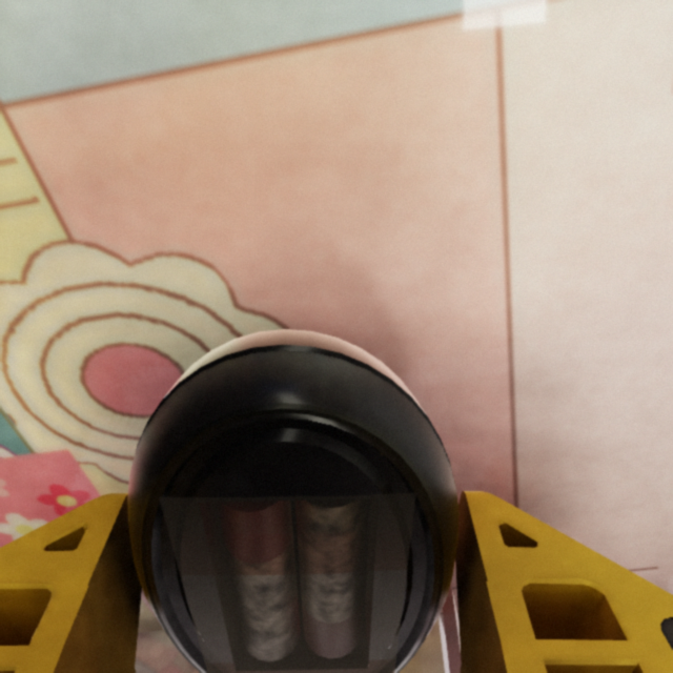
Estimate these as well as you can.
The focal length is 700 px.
Measured in 3D, the distance from the point at (x=90, y=625) to the point at (x=74, y=602) is 0.5 cm.
The depth of the point at (x=145, y=551) is 9.7 cm.
The scene depth at the point at (x=74, y=602) is 8.8 cm.
In this image, the depth of the point at (x=278, y=425) is roughly 8.2 cm.
The z-distance from the camera to the point at (x=329, y=359) is 8.2 cm.
The distance between the lens and the point at (x=90, y=625) is 9.1 cm.
From where the picture was taken, the point at (x=237, y=465) is about 8.5 cm away.
The vector from the point at (x=145, y=551) to the point at (x=237, y=465) has a length of 2.3 cm.
